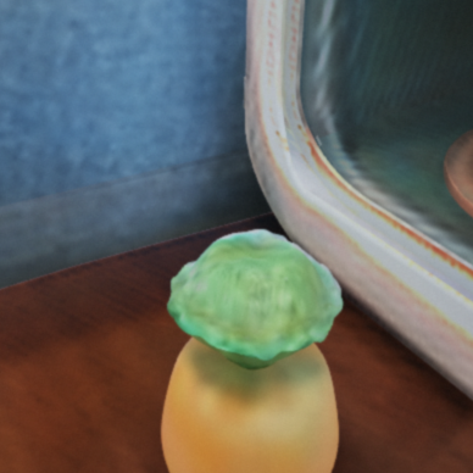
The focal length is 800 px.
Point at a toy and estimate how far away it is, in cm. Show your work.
Location: (229, 427)
Edge pixels: (172, 373), (331, 378)
Apparent span = √((331 − 172)² + (378 − 373)²) = 159 px
Real span ≈ 3.3 cm
Distance = focal length × real span / apparent span = 800 × 3.3 / 159 = 16.6 cm
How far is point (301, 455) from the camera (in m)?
0.159
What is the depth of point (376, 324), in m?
0.221
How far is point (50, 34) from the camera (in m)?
0.269
